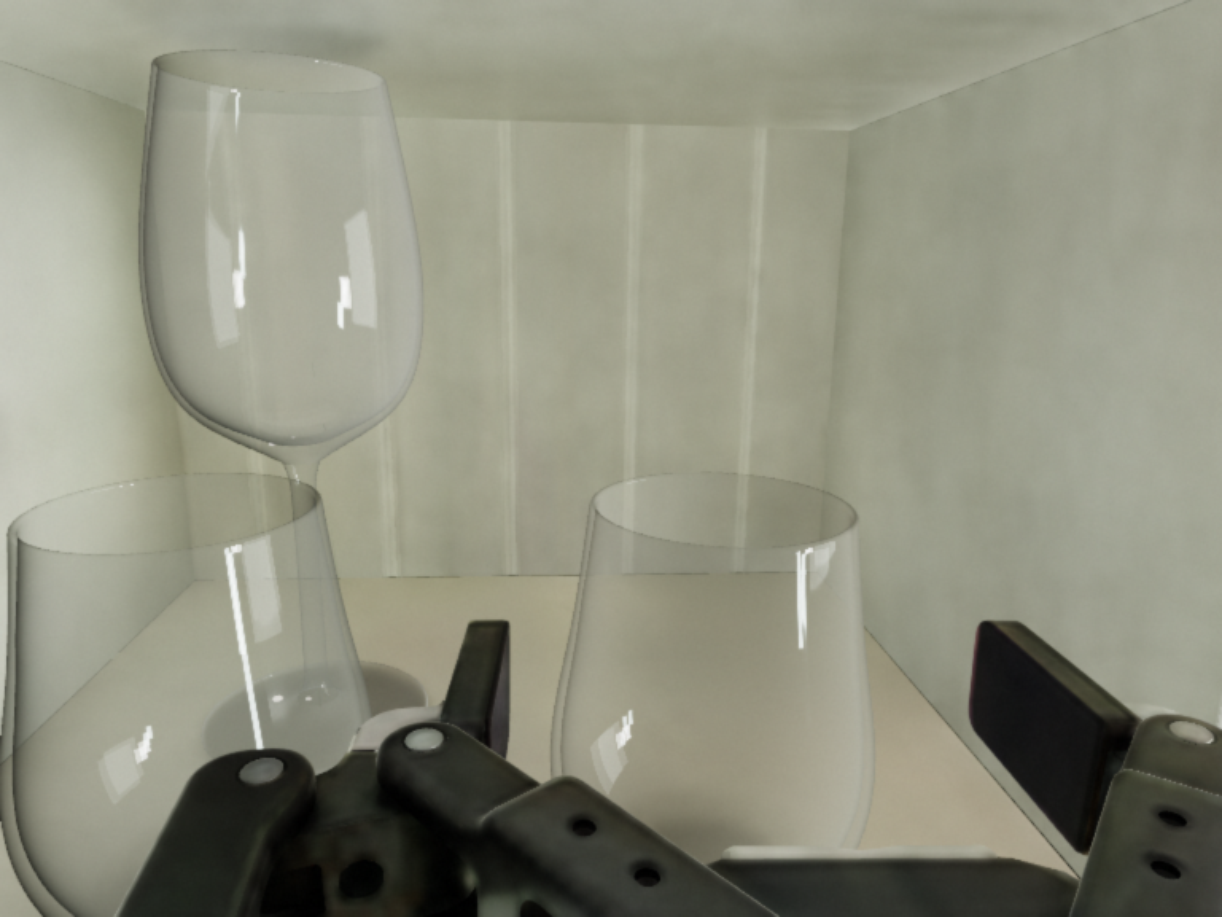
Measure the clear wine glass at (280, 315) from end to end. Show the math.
True span ≈ 12.5 cm
Opposite edges: (280, 52), (280, 461)
Span in the image = 461 − 52 = 409 px
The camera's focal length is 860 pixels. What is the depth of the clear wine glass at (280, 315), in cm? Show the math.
Distance = focal length × true span ÷ span in the image = 860 × 12.5 ÷ 409 = 26.3 cm
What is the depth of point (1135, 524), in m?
0.228
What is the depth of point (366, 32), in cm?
25.4
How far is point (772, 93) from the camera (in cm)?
33.9
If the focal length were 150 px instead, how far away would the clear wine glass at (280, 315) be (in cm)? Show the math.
Distance = focal length × true span ÷ span in the image = 150 × 12.5 ÷ 409 = 4.6 cm
